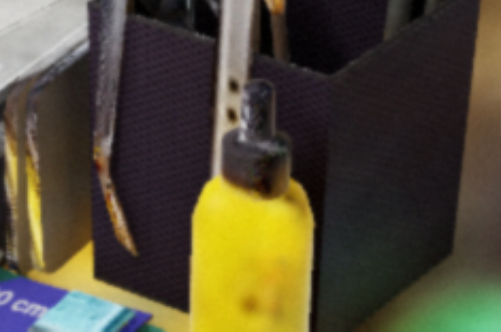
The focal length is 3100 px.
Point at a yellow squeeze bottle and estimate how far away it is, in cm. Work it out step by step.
Position in the image: (231, 262)
Endpoints: (192, 252), (311, 256)
Size in pixels = sqrt((311 - 192)^2 + (256 - 252)^2) = 119 px
Real size: about 3.4 cm
Depth = focal length * real size / size in pixels = 3100 * 3.4 / 119 = 88.6 cm
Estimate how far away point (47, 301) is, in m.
0.949
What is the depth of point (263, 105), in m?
0.872
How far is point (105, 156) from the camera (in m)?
0.941
